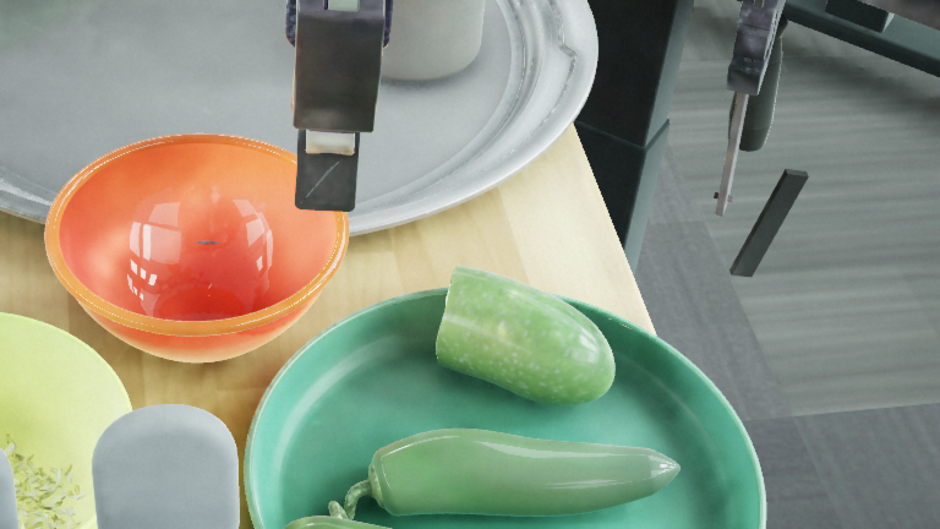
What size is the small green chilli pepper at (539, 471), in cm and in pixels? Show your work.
Physical size ≈ 11.2 cm
Edge pixels: (368, 475), (680, 469)
Apparent size = √((680 − 368)² + (475 − 469)²) = 312 px
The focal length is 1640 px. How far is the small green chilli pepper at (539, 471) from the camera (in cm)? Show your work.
Distance = focal length × physical size ÷ apparent size = 1640 × 11.2 ÷ 312 = 58.9 cm
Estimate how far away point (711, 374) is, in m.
1.722
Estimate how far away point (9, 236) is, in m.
0.677
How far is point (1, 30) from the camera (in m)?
0.776
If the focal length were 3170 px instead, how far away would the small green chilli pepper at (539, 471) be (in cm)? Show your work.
Distance = focal length × physical size ÷ apparent size = 3170 × 11.2 ÷ 312 = 113.8 cm
